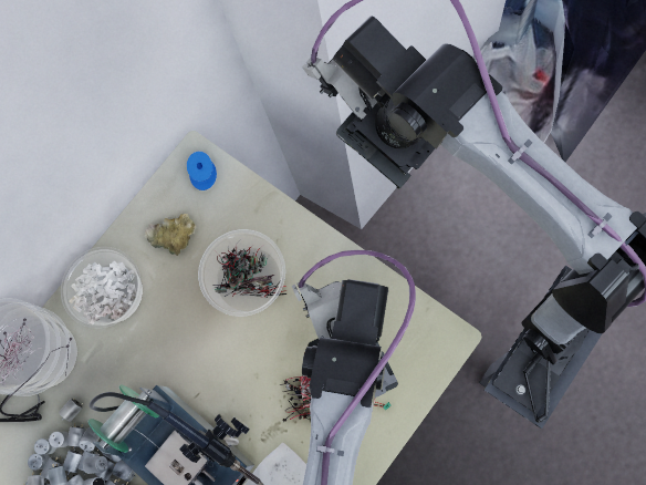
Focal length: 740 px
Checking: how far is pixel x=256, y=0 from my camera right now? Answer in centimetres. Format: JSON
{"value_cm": 102.6}
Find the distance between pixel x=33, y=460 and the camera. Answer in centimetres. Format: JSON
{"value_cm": 111.3}
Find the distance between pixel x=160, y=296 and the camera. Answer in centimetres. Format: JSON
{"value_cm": 118.8}
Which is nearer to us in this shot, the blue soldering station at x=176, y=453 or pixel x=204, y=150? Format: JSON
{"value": "blue soldering station at x=176, y=453"}
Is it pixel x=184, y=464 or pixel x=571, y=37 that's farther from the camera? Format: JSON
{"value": "pixel x=571, y=37"}
